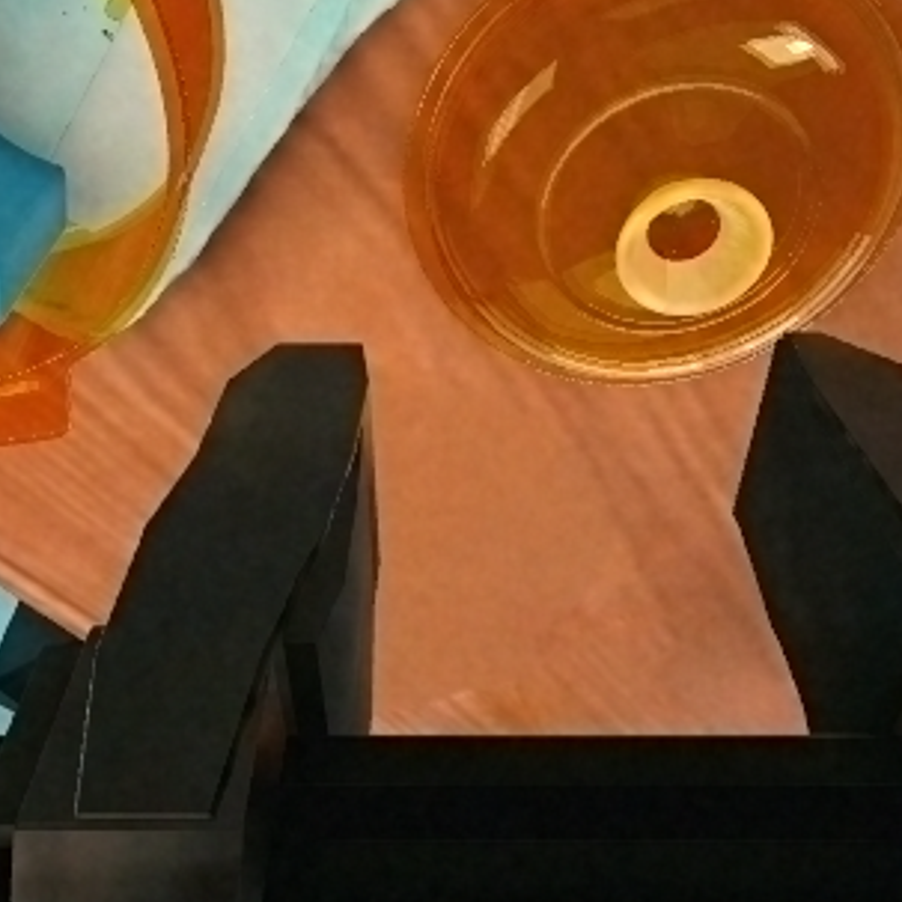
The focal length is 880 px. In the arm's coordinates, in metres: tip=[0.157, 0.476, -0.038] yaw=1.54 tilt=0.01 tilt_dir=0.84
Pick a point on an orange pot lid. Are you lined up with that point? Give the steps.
Orange pot lid: pixel (680, 174)
Where the gripper would land: (516, 187)
Gap right in the image ≈ 0.025 m
Gap up in the image ≈ 0.003 m
Image right, in the arm's axes = (cos(yaw), sin(yaw)) = (cos(1.54), sin(1.54)) = (0.031, 1.000)
Image up, in the arm's axes = (-sin(yaw), cos(yaw)) = (-1.000, 0.031)
Move = gap right × image right + gap up × image up = 0.025 × (0.031, 1.000) + 0.003 × (-1.000, 0.031) = (-0.002, 0.025) m
New position = tip + move = (0.157, 0.476) + (-0.002, 0.025) = (0.155, 0.501) m
Length of the move = √((-0.002)² + 0.025²) = 0.025 m
Lined up (within 0.02 m)? 0.025 ≥ 0.02, so no
